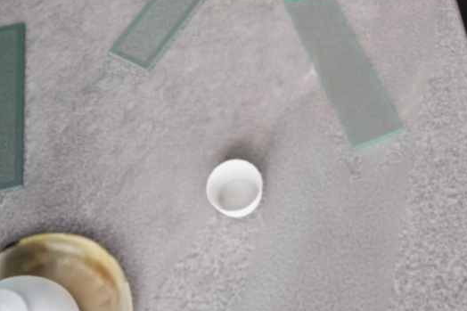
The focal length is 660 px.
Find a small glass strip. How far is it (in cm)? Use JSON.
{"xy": [155, 24], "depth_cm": 84.9}
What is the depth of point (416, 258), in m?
0.687
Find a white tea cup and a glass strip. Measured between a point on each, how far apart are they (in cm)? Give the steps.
White tea cup: pixel (235, 183), depth ≈ 73.0 cm
Glass strip: pixel (359, 111), depth ≈ 77.4 cm
Offset in the image plane ≈ 15.9 cm
Depth offset = 77.4 − 73.0 = 4.4 cm
Straight-line distance = √(offset in the image plane² + depth offset²) = √(15.9² + 4.4²) = 16.5 cm
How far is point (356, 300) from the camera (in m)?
0.667
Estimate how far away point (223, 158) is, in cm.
75.4
